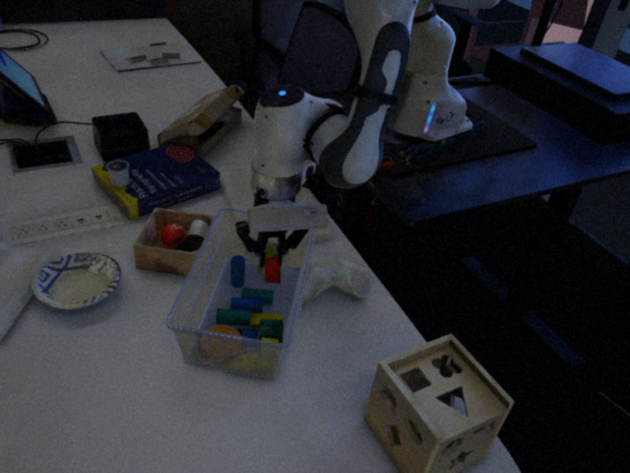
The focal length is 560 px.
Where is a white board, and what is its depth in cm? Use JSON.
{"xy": [122, 63], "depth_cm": 192.0}
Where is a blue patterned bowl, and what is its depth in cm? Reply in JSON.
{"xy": [55, 278], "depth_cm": 106.9}
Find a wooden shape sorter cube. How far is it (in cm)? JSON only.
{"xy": [450, 434], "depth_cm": 75.3}
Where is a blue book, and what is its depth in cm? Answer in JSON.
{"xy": [173, 173], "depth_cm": 133.7}
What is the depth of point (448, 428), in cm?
76.0
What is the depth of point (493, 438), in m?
0.841
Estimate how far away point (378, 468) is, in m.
0.845
